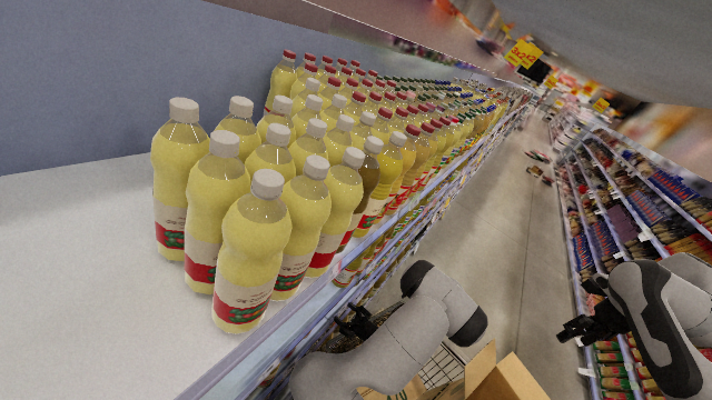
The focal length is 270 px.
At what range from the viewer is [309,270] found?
0.493m

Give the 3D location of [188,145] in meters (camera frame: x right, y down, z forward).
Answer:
(-0.207, -0.068, 0.331)

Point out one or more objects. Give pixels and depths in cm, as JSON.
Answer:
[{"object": "white cap oil bottles", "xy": [237, 217], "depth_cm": 27.6}]

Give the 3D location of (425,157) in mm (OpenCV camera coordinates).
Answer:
(172, -106, 661)

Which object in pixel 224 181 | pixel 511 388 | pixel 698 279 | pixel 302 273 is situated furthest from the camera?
pixel 511 388

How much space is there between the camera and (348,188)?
39.6 centimetres

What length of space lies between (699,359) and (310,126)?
661mm

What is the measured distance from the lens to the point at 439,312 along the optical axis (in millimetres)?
535

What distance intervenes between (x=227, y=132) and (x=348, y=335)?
92.1cm

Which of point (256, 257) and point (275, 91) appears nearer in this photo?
point (256, 257)

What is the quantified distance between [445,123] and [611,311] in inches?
23.72

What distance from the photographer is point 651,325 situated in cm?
44.2

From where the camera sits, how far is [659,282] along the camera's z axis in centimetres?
47.9

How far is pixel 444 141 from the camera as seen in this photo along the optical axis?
780mm

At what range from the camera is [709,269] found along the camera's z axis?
0.509 meters

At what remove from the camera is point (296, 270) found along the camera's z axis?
15.96 inches

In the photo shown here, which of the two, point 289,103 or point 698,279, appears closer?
point 289,103

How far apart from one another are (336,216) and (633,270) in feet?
1.904
